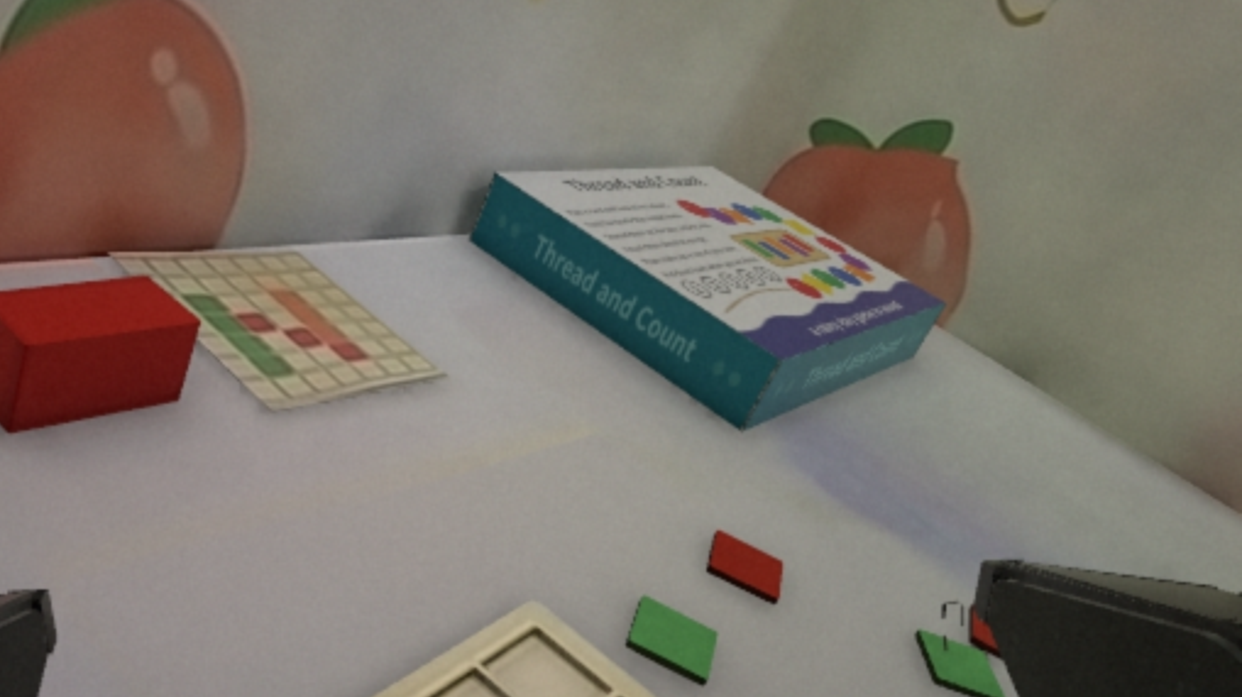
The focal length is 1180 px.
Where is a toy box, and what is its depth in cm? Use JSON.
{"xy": [663, 280], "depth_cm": 49.9}
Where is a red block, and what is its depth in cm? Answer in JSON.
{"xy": [18, 363], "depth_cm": 30.7}
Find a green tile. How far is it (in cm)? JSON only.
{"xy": [688, 651], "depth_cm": 33.8}
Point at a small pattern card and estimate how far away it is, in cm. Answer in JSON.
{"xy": [304, 331], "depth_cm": 42.0}
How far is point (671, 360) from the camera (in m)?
0.50
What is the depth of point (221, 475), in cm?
33.6
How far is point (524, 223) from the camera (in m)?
0.54
